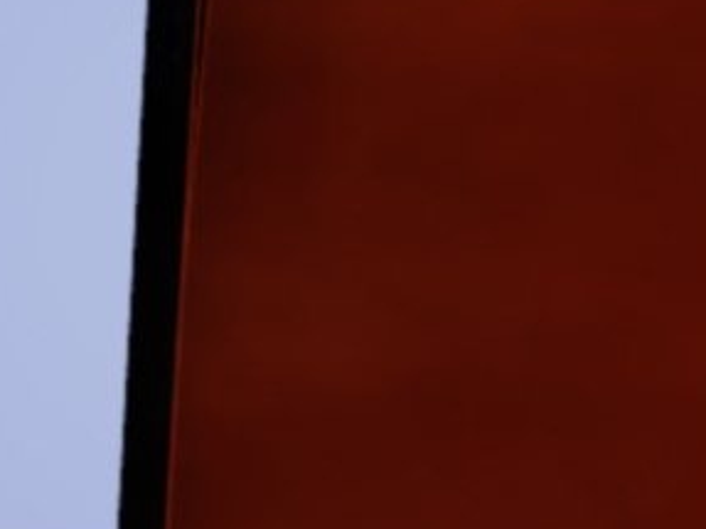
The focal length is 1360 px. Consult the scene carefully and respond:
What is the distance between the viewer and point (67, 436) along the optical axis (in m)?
0.14

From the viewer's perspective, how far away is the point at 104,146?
13.8 centimetres

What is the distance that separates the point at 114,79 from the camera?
13.7 centimetres

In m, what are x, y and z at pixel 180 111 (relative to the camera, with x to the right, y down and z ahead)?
(-0.018, -0.016, 0.139)

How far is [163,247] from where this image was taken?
140 mm

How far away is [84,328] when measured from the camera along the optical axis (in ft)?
0.46

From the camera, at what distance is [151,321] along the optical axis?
5.56 inches

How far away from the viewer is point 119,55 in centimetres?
13.7

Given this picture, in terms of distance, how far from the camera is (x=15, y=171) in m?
0.14

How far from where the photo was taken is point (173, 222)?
14.0cm
